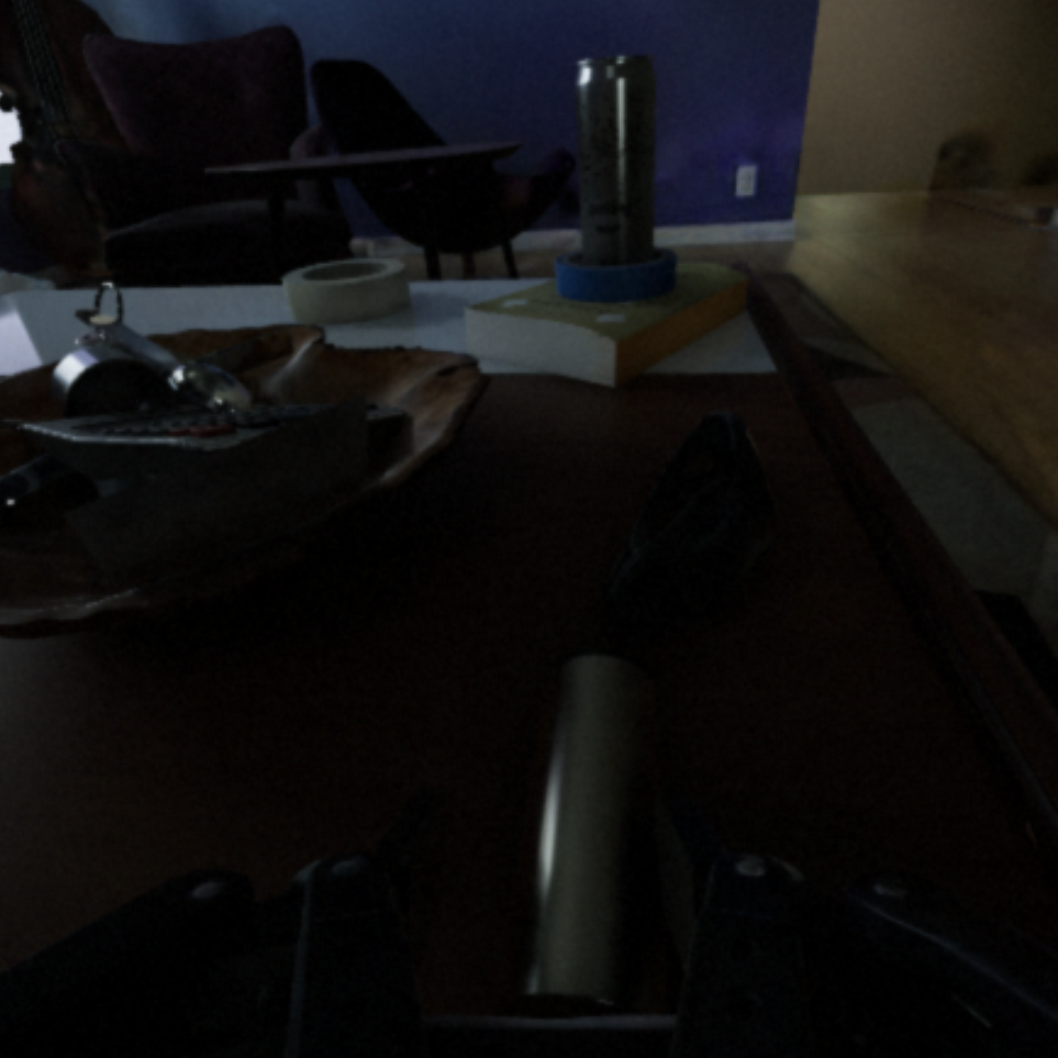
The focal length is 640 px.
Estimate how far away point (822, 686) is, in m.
0.201
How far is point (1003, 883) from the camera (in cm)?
14.8
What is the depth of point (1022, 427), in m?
1.229
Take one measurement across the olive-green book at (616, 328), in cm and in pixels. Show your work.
True span ≈ 23.2 cm
Edges: (466, 346), (738, 314)
Apparent span = √((738 - 466)² + (346 - 314)²) = 274 px
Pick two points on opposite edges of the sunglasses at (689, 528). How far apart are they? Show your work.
True span ≈ 5.2 cm
Edges: (646, 504), (757, 566)
Apparent span = √((757 - 646)² + (566 - 504)²) = 127 px
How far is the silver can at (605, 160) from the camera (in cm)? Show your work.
True span ≈ 5.6 cm
Edges: (577, 160), (655, 160)
Apparent span = 655 - 577 = 78 px
Depth = focal length × true span / apparent span = 640 × 5.6 / 78 = 45.9 cm
